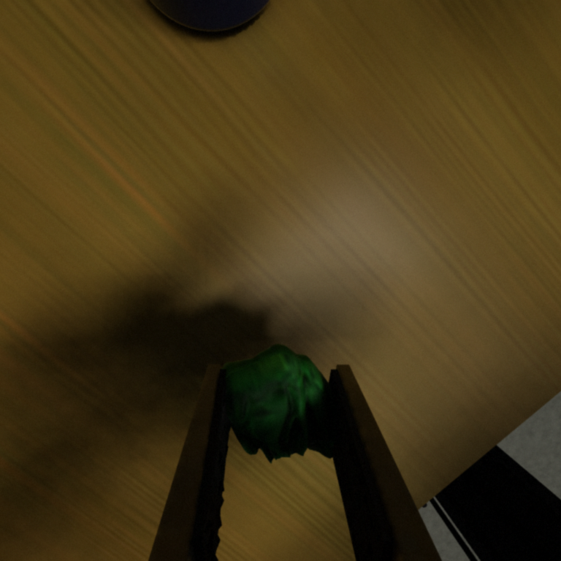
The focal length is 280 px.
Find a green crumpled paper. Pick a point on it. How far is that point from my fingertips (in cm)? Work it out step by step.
Where the fingertips would meet: pixel (277, 394), depth ≈ 9.6 cm
Green crumpled paper: pixel (267, 415), depth ≈ 8.3 cm
Ahead = object depth − fingertip depth = 8.3 − 9.6 = -1.3 cm
Right of the fingertips ≈ -0.4 cm
Down from the fingertips ≈ 0.1 cm
Total distance = √(ahead² + right² + down²) = √((-1.3)² + (-0.4)² + 0.1²) = 1.4 cm
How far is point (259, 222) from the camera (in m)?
0.141
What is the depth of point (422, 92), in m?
0.134
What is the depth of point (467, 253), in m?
0.148
